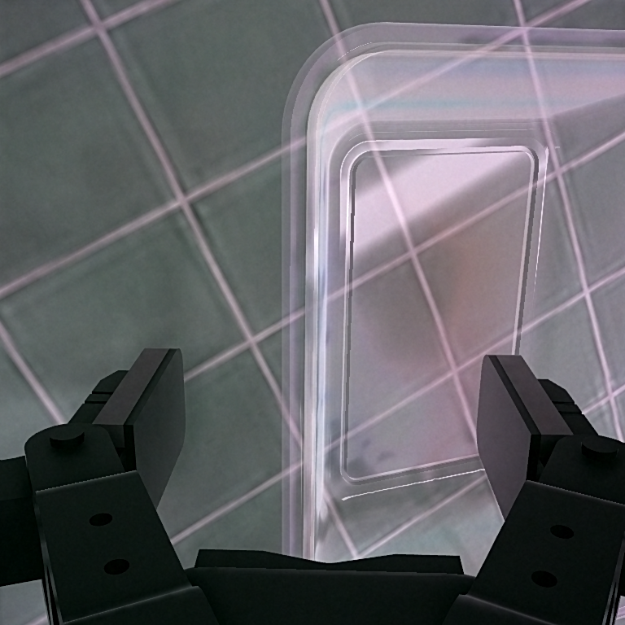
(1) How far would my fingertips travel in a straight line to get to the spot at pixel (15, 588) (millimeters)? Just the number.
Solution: 95
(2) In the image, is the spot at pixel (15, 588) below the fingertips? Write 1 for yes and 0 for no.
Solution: 1
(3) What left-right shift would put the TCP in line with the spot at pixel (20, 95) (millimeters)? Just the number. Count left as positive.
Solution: 63
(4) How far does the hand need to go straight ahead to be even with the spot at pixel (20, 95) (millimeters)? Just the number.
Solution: 13
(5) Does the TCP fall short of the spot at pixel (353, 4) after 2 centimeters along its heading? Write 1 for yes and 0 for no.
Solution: 1
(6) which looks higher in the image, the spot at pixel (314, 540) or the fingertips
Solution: the fingertips
